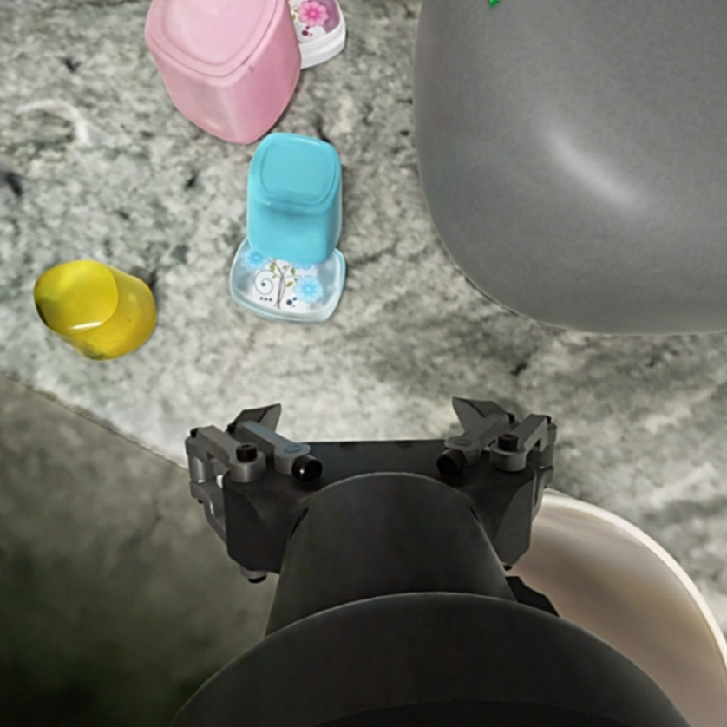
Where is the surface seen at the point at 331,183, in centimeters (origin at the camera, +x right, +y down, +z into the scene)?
(-3.5, -19.6, 43.9)

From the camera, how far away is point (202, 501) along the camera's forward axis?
150mm

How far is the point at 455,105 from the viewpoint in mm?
367

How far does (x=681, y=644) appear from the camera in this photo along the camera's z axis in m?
0.259

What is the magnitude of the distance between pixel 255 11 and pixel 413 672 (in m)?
0.594

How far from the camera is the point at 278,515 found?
103 millimetres

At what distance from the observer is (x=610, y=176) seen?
0.301m

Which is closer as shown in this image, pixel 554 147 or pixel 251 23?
pixel 554 147

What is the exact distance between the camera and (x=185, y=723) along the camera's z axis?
4.0 cm

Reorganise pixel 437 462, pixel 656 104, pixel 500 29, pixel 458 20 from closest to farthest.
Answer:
pixel 437 462 → pixel 656 104 → pixel 500 29 → pixel 458 20

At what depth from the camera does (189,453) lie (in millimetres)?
149

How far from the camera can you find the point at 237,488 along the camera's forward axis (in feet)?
0.362

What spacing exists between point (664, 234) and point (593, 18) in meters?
0.174

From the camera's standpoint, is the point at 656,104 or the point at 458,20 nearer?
the point at 656,104

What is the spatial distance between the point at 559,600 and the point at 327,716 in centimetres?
42.3

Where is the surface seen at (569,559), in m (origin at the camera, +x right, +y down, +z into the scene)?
(0.173, 0.164, 0.335)

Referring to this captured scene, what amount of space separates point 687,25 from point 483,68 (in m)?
0.156
